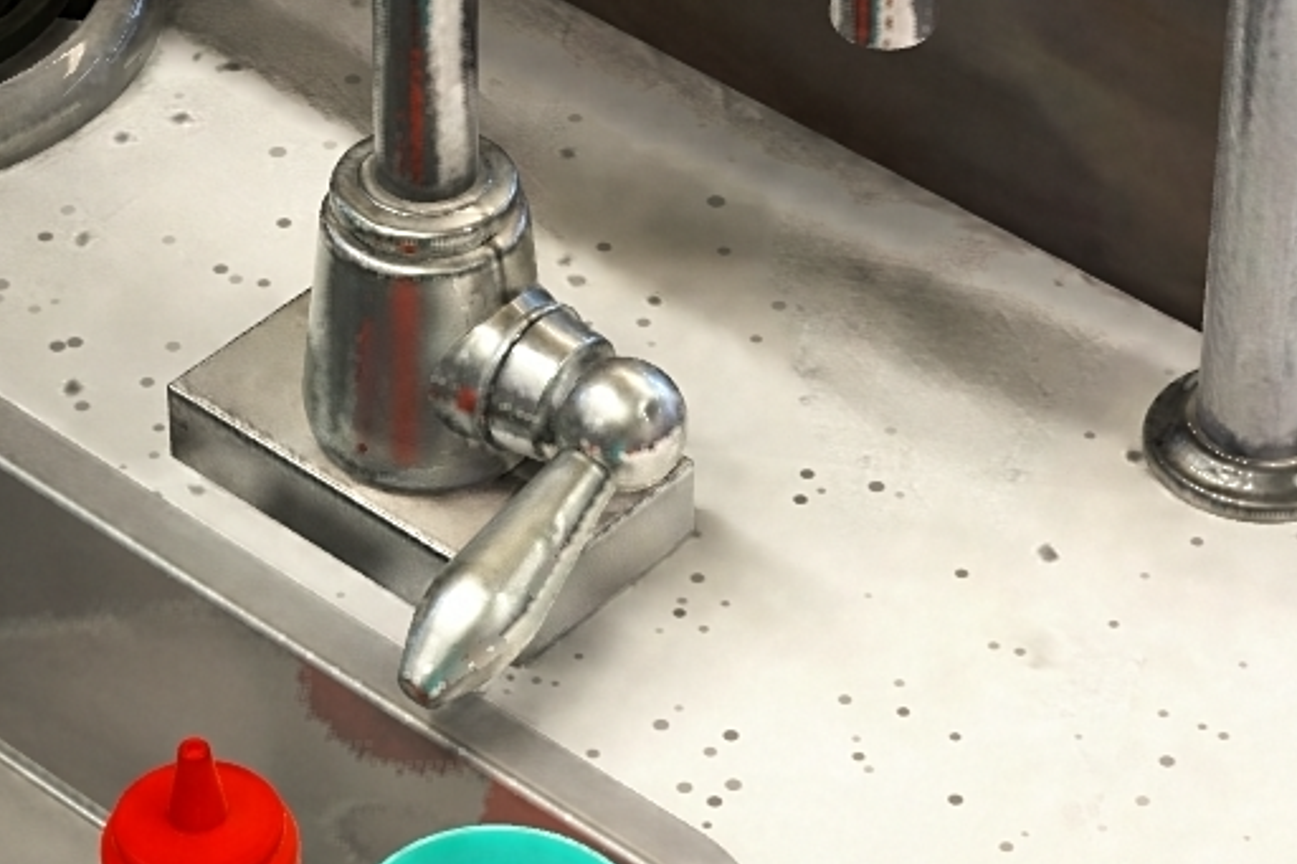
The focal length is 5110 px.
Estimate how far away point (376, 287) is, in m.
0.911
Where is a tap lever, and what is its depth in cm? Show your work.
Position in the image: (586, 429)
Opposite edges: (413, 699), (624, 357)
Apparent size = √((624 − 413)² + (699 − 357)²) = 402 px
Real size ≈ 7.2 cm
Depth = focal length × real size ÷ apparent size = 5110 × 7.2 ÷ 402 = 91.5 cm
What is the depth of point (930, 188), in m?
1.037
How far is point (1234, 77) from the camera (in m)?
0.910
